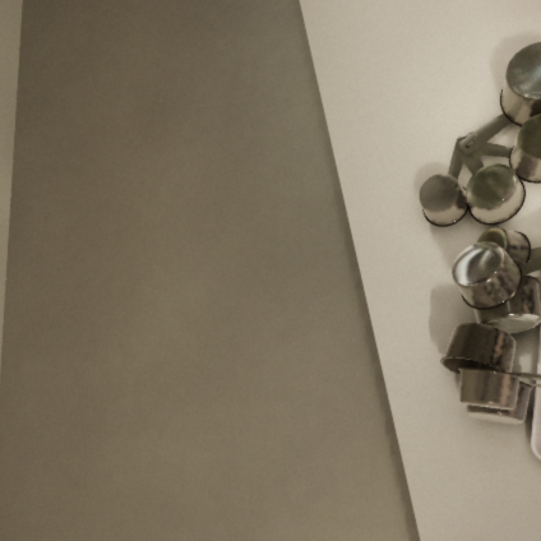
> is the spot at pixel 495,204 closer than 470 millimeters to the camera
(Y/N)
N.
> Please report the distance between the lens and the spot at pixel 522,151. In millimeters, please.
~751 millimeters.
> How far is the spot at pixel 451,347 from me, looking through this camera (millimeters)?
~681 millimeters.
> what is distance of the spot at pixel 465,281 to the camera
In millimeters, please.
~663 millimeters.
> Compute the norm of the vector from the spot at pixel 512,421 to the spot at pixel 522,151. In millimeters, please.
~306 millimeters.
